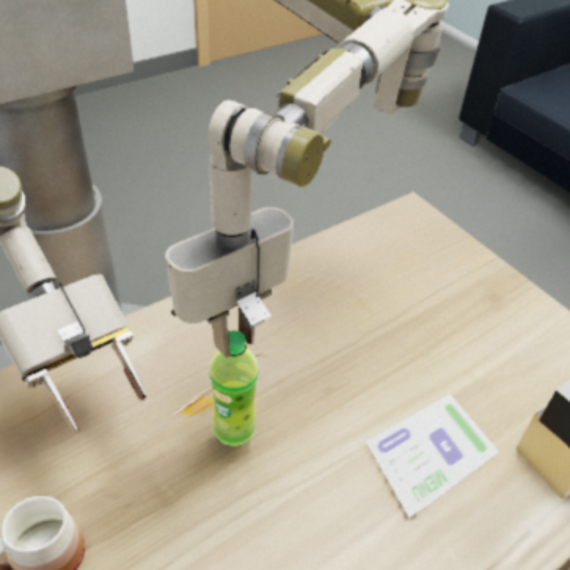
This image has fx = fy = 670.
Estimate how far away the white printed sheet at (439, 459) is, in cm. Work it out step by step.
Actual span ~ 13.4 cm
Opposite edges: (413, 414), (454, 484)
Span in the image = sqrt((454 - 413)**2 + (484 - 414)**2) = 81 px
Depth = focal length * actual span / span in the image = 670 * 13.4 / 81 = 110.8 cm
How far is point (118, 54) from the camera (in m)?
0.907
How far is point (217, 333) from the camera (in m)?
0.823
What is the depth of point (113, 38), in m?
0.889
